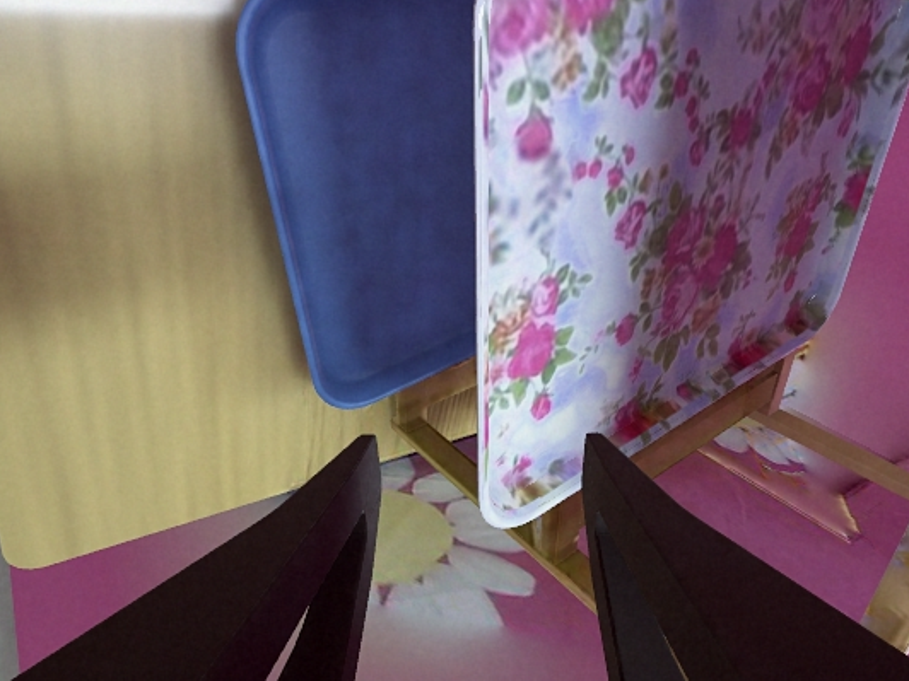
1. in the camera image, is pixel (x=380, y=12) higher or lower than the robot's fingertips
higher
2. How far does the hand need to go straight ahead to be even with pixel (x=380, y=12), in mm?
228 millimetres
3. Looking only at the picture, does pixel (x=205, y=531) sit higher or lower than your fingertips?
lower
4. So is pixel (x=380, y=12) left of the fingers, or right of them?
left
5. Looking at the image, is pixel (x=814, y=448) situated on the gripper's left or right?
right
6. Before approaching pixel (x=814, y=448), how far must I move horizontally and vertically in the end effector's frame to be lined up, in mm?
right by 228 millimetres, then down by 197 millimetres
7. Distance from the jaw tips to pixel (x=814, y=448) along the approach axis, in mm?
229 millimetres
